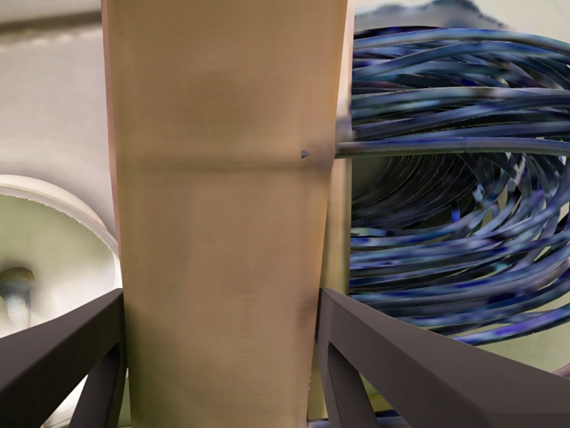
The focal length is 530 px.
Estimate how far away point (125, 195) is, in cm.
10.9
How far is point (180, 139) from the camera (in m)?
0.106
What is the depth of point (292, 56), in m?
0.102
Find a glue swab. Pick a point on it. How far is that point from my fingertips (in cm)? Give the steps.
Where the fingertips would meet: pixel (223, 311), depth ≈ 13.1 cm
Glue swab: pixel (15, 300), depth ≈ 21.4 cm
Forward = object depth − fingertip depth = 21.4 − 13.1 = 8.3 cm
Right of the fingertips ≈ -8.4 cm
Down from the fingertips ≈ 1.3 cm
Total distance = √(forward² + right² + down²) = √(8.3² + (-8.4)² + 1.3²) = 11.9 cm
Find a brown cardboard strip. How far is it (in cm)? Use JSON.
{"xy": [247, 51], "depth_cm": 10.1}
